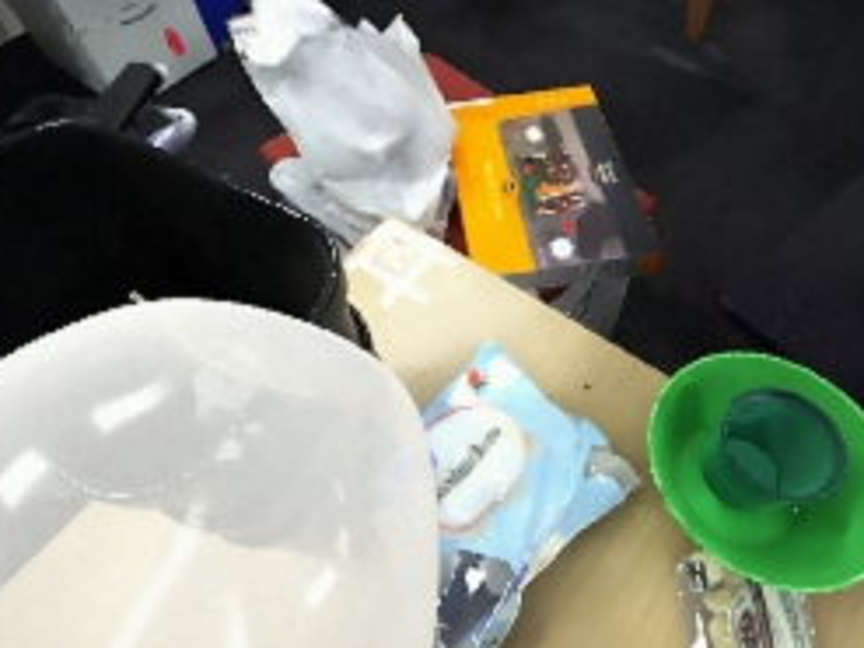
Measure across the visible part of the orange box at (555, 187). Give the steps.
Physical span ≈ 25.3 cm
Opposite edges: (458, 201), (629, 177)
Span in the image = sqrt((629 - 458)^2 + (201 - 177)^2) = 173 px
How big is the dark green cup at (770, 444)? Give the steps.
Physical span ≈ 7.7 cm
Opposite edges: (759, 388), (783, 507)
Span in the image = sqrt((783 - 759)^2 + (507 - 388)^2) = 121 px
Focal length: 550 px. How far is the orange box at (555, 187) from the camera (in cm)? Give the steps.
Distance from the camera = focal length * physical span / span in the image = 550 * 25.3 / 173 = 80.4 cm
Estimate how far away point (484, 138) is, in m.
0.871
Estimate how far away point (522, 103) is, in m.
0.912
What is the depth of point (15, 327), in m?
0.295
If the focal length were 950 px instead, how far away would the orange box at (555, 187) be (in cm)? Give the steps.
Distance from the camera = focal length * physical span / span in the image = 950 * 25.3 / 173 = 138.9 cm
